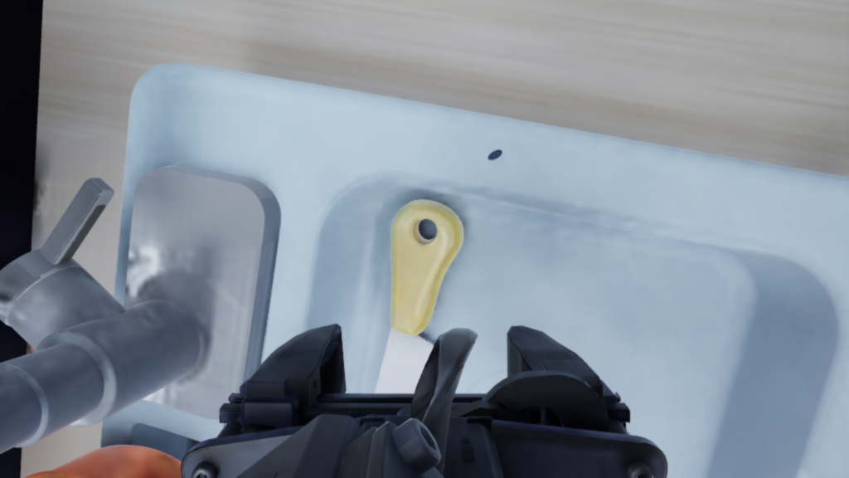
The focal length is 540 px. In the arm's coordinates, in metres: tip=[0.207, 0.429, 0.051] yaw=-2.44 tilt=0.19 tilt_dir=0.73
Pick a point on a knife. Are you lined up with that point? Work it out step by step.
Knife: pixel (407, 351)
Where the gripper would land: (452, 308)
Error right in the image ≈ -0.019 m
Error up in the image ≈ -0.019 m
Image right, in the arm's axes = (cos(yaw), sin(yaw)) = (cos(-2.44), sin(-2.44)) = (-0.764, -0.645)
Image up, in the arm's axes = (-sin(yaw), cos(yaw)) = (0.645, -0.764)
Move = error right × image right + error up × image up = -0.019 × (-0.764, -0.645) + (-0.019) × (0.645, -0.764) = (0.002, 0.027) m
Goal = tip + move = (0.207, 0.429) + (0.002, 0.027) = (0.209, 0.456) m
Length of the move = √(0.002² + 0.027²) = 0.027 m
Lined up (within 0.02 m)? 0.027 ≥ 0.02, so no
